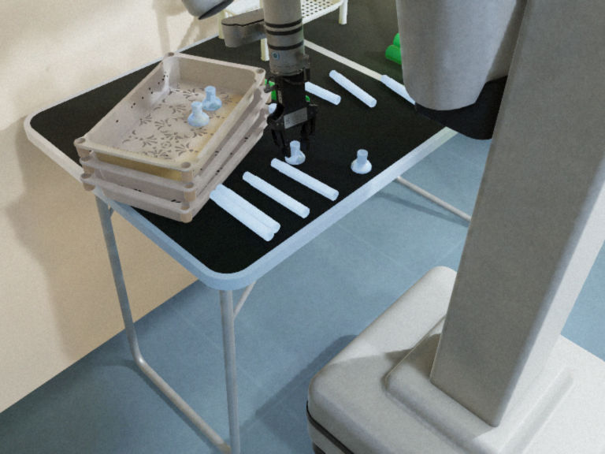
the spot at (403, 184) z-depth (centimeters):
221.5
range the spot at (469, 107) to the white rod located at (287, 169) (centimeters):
33.6
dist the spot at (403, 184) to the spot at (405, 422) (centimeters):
114.8
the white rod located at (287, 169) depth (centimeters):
105.3
